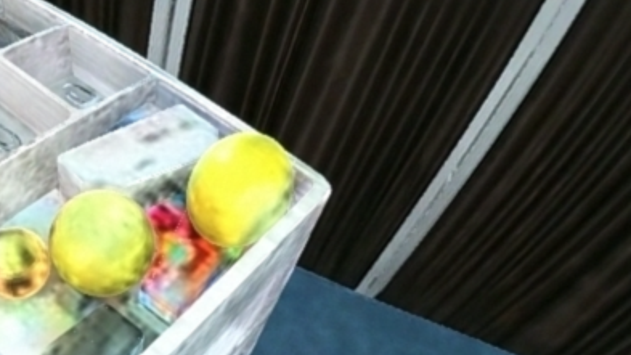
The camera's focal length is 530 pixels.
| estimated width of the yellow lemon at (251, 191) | 40 mm |
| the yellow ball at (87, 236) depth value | 152 mm |
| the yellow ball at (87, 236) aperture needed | 33 mm |
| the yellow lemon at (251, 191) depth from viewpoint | 162 mm |
